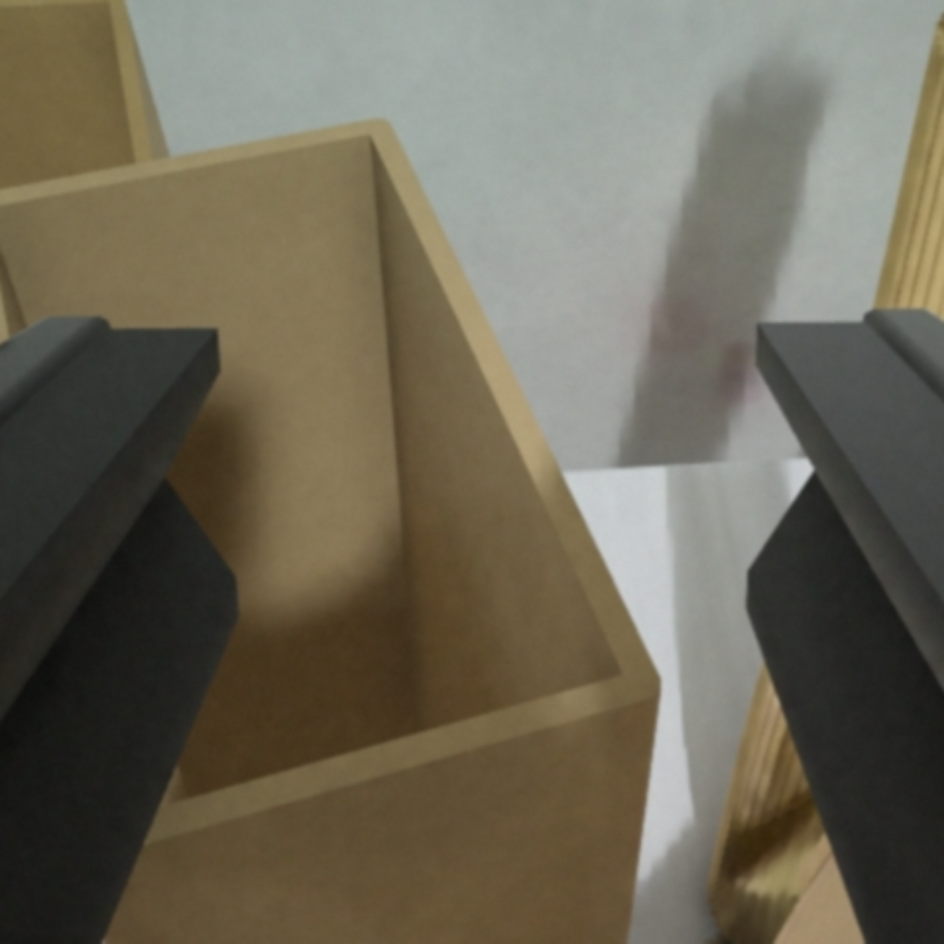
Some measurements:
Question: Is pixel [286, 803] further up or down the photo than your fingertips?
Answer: Down.

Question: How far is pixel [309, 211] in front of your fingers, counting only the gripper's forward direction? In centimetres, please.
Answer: 9 cm.

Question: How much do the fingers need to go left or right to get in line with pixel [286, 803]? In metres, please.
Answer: 0.02 m left.

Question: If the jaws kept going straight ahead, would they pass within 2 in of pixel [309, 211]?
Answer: Yes.

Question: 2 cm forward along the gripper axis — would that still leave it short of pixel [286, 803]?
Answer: No.

